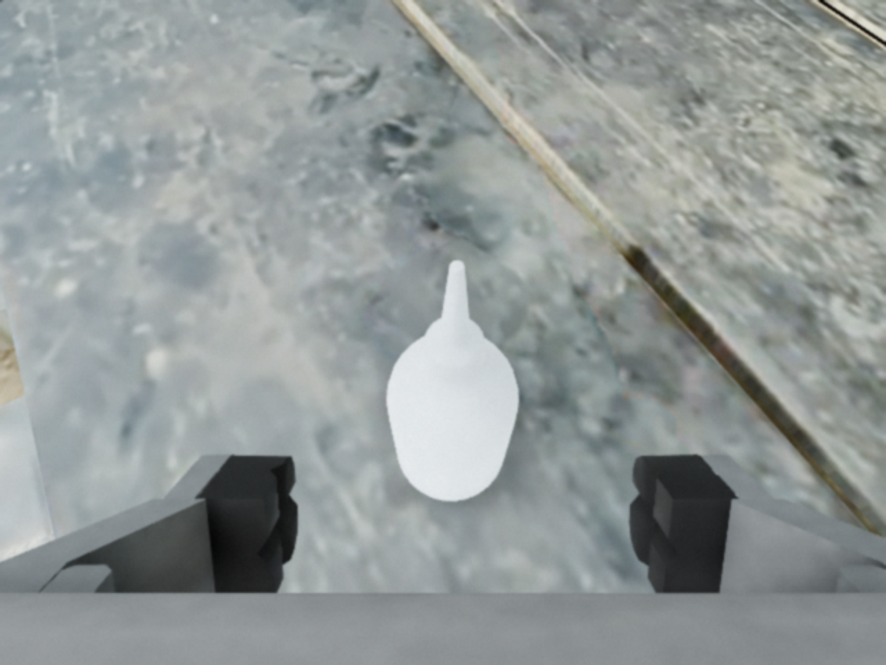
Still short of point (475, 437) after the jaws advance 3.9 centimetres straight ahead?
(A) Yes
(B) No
B
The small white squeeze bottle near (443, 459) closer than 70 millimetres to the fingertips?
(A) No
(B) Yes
B
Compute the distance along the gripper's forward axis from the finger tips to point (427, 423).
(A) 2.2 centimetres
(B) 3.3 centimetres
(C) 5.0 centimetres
A
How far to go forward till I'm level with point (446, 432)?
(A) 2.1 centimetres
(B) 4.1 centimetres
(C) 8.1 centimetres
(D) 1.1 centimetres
A
